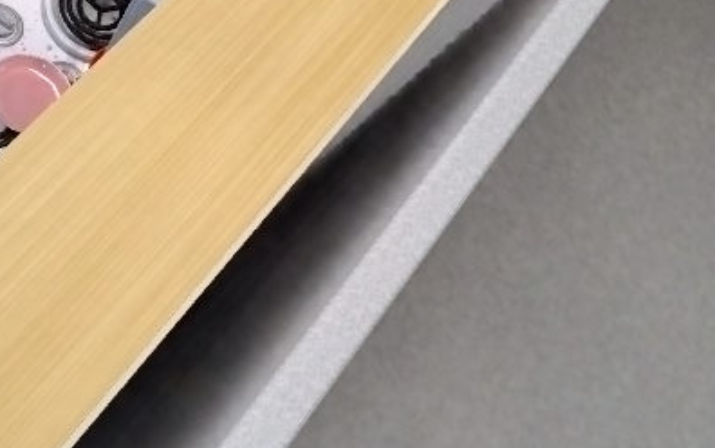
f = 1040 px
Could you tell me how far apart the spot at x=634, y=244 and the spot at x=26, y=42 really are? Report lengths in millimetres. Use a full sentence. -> Measured in 3D, the distance from the spot at x=634, y=244 to the spot at x=26, y=42 is 1542 mm.
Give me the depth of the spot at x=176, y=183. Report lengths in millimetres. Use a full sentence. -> The spot at x=176, y=183 has a depth from the camera of 715 mm.
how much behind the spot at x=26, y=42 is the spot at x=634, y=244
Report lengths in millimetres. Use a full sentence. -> Relative to the camera, the spot at x=634, y=244 is deeper than the spot at x=26, y=42 by 1161 mm.
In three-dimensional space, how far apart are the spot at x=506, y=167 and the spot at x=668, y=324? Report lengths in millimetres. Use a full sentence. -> From the spot at x=506, y=167 to the spot at x=668, y=324 it is 492 mm.
